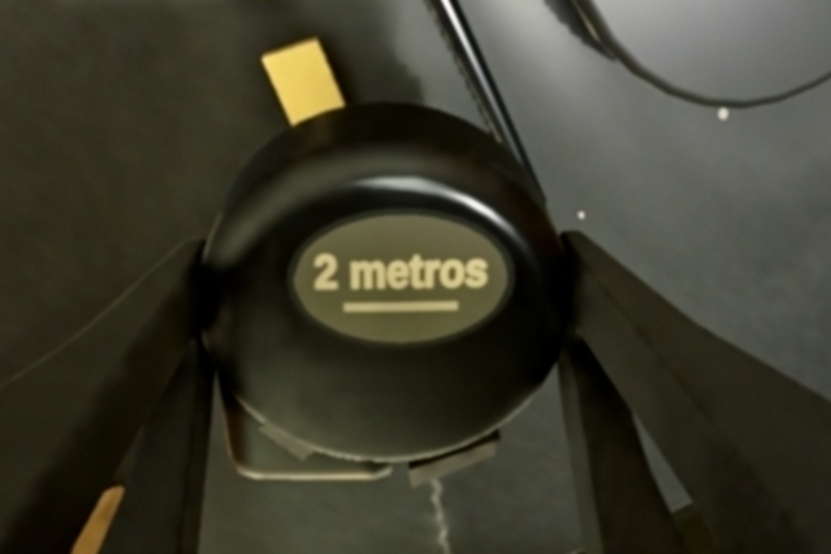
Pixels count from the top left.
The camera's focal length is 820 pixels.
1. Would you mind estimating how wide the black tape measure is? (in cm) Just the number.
5
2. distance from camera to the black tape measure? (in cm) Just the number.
10
